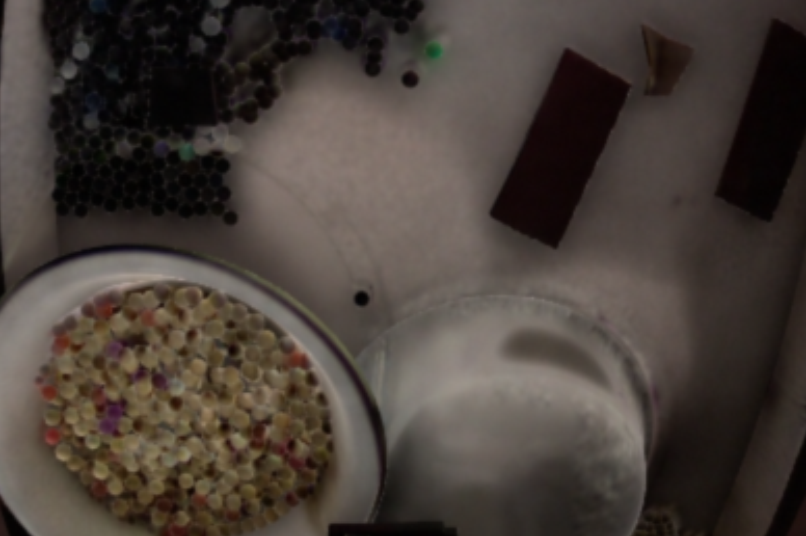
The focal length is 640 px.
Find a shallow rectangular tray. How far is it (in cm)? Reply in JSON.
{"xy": [410, 188], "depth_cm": 17.4}
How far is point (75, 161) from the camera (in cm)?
16.7
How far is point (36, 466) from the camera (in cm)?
16.1
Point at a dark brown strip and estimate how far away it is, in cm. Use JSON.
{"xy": [549, 142], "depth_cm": 16.7}
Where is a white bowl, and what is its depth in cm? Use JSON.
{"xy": [9, 414], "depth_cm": 15.2}
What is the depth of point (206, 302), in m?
0.153
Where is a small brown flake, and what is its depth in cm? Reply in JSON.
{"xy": [665, 69], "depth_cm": 16.1}
